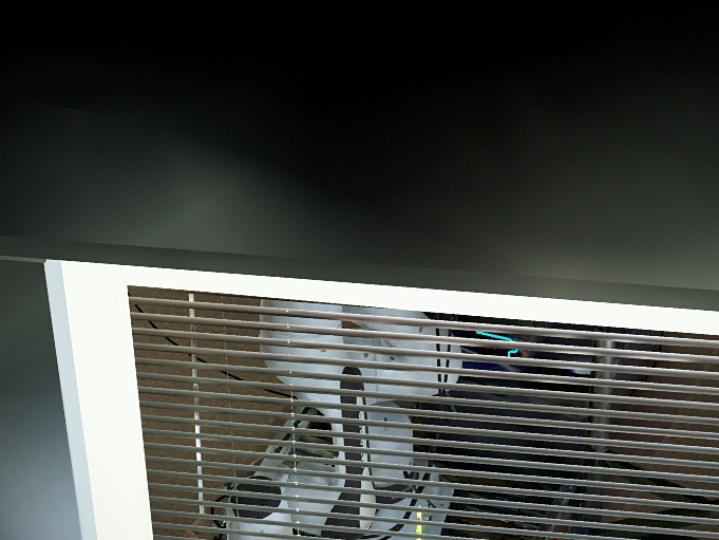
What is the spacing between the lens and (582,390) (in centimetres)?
349.6

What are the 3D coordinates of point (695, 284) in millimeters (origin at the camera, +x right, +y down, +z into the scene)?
(304, 13, 2035)

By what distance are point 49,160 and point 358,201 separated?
287 mm

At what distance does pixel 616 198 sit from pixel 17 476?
72.0cm

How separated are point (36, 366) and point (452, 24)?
1.932 ft

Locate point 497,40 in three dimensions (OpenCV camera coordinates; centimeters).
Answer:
(11.8, -19.5, 191.2)

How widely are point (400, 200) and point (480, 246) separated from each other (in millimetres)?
86

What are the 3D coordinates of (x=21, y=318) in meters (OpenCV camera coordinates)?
(-0.328, 0.047, 2.185)

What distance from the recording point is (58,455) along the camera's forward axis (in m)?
2.291

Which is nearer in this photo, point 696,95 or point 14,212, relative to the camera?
point 696,95

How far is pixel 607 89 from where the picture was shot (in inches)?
75.76

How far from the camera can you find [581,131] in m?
1.954

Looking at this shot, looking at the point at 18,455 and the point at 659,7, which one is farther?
the point at 18,455

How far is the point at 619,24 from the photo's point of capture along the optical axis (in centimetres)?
188.4

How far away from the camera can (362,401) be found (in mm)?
3027

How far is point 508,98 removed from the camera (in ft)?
6.383

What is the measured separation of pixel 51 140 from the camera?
204.7 centimetres

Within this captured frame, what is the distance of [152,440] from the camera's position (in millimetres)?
5001

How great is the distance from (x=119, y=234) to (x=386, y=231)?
25.4 cm

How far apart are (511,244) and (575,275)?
66 millimetres

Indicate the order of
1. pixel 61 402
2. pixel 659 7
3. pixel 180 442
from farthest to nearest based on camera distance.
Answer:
pixel 180 442 > pixel 61 402 > pixel 659 7

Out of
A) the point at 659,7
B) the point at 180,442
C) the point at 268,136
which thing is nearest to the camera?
the point at 659,7

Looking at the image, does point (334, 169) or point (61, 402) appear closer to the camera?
point (334, 169)
